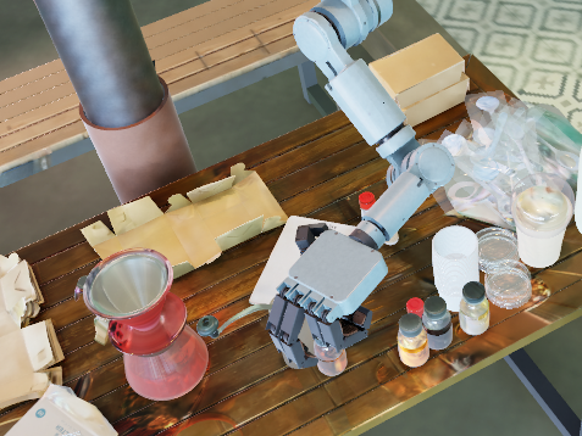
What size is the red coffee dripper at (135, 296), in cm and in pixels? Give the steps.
Actual size ≈ 14.4 cm
Opposite edges: (104, 259), (173, 342)
Size in pixels = √((173 - 104)² + (342 - 259)²) = 108 px
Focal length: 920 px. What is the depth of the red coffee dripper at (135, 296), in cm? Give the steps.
Distance from the camera = focal length · actual size / size in pixels = 920 · 14.4 / 108 = 122.7 cm
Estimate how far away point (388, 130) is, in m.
1.26
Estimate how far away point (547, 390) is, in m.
2.08
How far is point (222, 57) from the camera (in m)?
2.31
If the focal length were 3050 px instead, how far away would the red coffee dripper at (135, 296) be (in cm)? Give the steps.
Distance from the camera = focal length · actual size / size in pixels = 3050 · 14.4 / 108 = 406.7 cm
